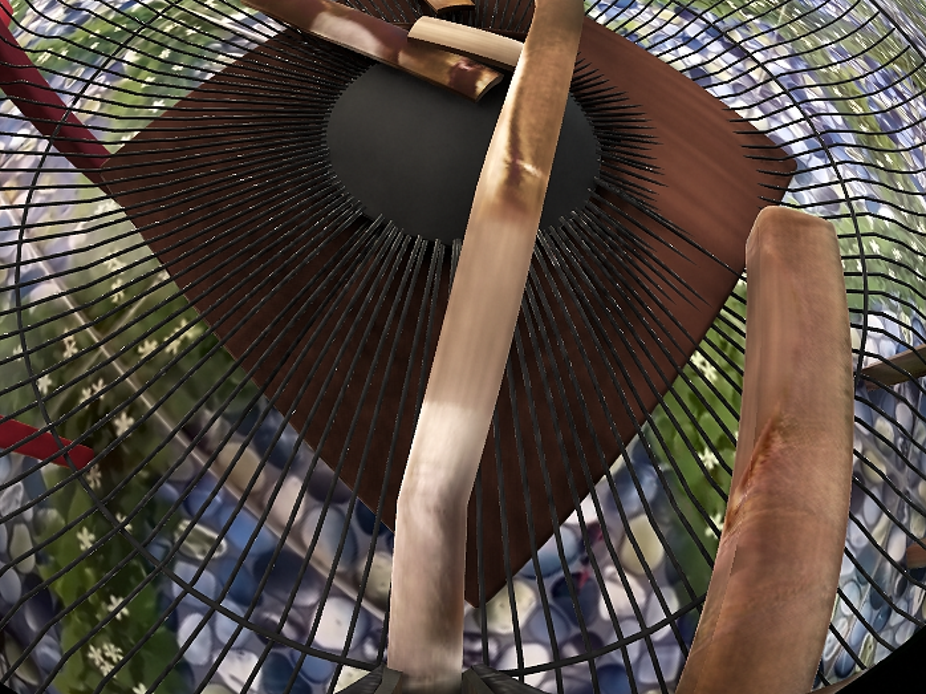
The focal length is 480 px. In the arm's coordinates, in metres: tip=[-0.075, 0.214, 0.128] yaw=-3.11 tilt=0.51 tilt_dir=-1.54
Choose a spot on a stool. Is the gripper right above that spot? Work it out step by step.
Stool: at (689, 161)
Spot straight below the gripper: (423, 551)
Offset right in the picture ≈ 0.102 m
Offset up in the picture ≈ 0.151 m
Picture right, in the arm's axes = (cos(yaw), sin(yaw)) = (cos(-3.11), sin(-3.11)) = (-1.000, -0.032)
Picture up, in the arm's axes = (-sin(yaw), cos(yaw)) = (0.032, -1.000)
Move = offset right × picture right + offset up × picture up = 0.102 × (-1.000, -0.032) + 0.151 × (0.032, -1.000) = (-0.097, -0.154) m
New position = tip + move = (-0.075, 0.214) + (-0.097, -0.154) = (-0.172, 0.060) m
Length of the move = √((-0.097)² + (-0.154)²) = 0.182 m
Lined up (within 0.02 m)? 0.182 ≥ 0.02, so no
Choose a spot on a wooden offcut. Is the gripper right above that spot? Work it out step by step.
Wooden offcut: at (801, 327)
Spot straight below the gripper: (423, 551)
Offset right in the picture ≈ 0.097 m
Offset up in the picture ≈ 0.070 m
Picture right, in the arm's axes = (cos(yaw), sin(yaw)) = (cos(-3.11), sin(-3.11)) = (-1.000, -0.032)
Picture up, in the arm's axes = (-sin(yaw), cos(yaw)) = (0.032, -1.000)
Move = offset right × picture right + offset up × picture up = 0.097 × (-1.000, -0.032) + 0.070 × (0.032, -1.000) = (-0.095, -0.073) m
New position = tip + move = (-0.075, 0.214) + (-0.095, -0.073) = (-0.170, 0.141) m
Length of the move = √((-0.095)² + (-0.073)²) = 0.120 m
Lined up (within 0.02 m)? 0.120 ≥ 0.02, so no
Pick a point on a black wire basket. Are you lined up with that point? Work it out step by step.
Black wire basket: at (415, 137)
Spot straight below the gripper: (423, 551)
Offset right in the picture ≈ -0.004 m
Offset up in the picture ≈ 0.151 m
Picture right, in the arm's axes = (cos(yaw), sin(yaw)) = (cos(-3.11), sin(-3.11)) = (-1.000, -0.032)
Picture up, in the arm's axes = (-sin(yaw), cos(yaw)) = (0.032, -1.000)
Move = offset right × picture right + offset up × picture up = -0.004 × (-1.000, -0.032) + 0.151 × (0.032, -1.000) = (0.009, -0.151) m
New position = tip + move = (-0.075, 0.214) + (0.009, -0.151) = (-0.066, 0.063) m
Length of the move = √(0.009² + (-0.151)²) = 0.151 m
Lined up (within 0.02 m)? 0.151 ≥ 0.02, so no
